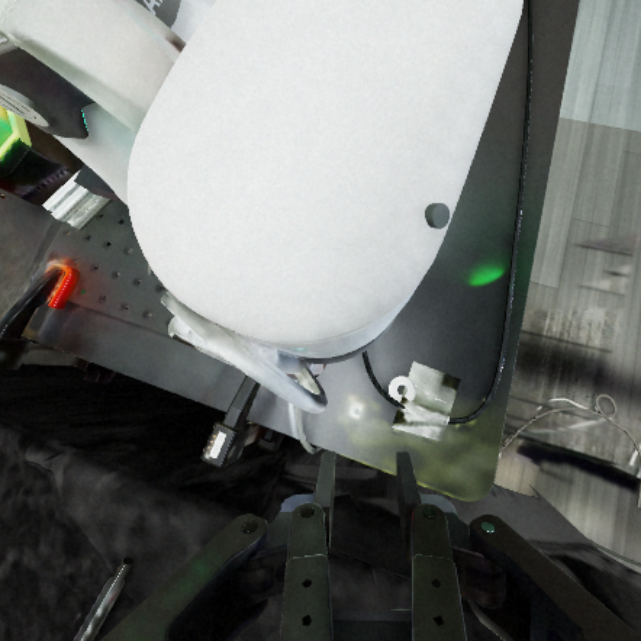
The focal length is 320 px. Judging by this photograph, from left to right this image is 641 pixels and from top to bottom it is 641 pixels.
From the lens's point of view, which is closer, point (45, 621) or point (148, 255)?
point (148, 255)

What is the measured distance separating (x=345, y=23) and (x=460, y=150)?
0.142 ft

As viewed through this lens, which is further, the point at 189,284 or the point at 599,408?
the point at 599,408

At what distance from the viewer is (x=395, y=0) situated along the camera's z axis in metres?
0.071

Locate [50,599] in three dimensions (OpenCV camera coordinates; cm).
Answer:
(-16.5, 16.9, 25.8)

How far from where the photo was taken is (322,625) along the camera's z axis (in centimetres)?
8.5

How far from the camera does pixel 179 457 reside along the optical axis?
0.298m

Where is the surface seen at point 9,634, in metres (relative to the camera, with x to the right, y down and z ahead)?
(-0.187, 0.188, 0.260)

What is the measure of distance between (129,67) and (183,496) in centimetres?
24.4

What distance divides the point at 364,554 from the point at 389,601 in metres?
0.025

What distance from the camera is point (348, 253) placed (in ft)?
0.225

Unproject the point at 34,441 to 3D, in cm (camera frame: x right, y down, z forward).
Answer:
(-19.9, 7.9, 27.7)

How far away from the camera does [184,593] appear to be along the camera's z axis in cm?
10.1

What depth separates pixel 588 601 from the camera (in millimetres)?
86

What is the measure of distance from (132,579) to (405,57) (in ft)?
1.026

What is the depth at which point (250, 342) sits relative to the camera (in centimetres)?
9.9

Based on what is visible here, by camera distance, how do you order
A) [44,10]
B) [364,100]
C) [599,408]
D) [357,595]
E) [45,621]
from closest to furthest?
[364,100]
[44,10]
[357,595]
[45,621]
[599,408]

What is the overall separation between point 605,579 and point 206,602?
0.306 metres

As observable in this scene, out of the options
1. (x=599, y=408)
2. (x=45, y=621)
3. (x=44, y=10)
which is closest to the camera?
(x=44, y=10)

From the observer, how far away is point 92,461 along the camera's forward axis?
0.869 ft

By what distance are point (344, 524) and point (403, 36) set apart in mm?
281

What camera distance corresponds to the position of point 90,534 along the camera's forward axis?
0.255 metres

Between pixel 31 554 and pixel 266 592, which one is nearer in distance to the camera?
pixel 266 592
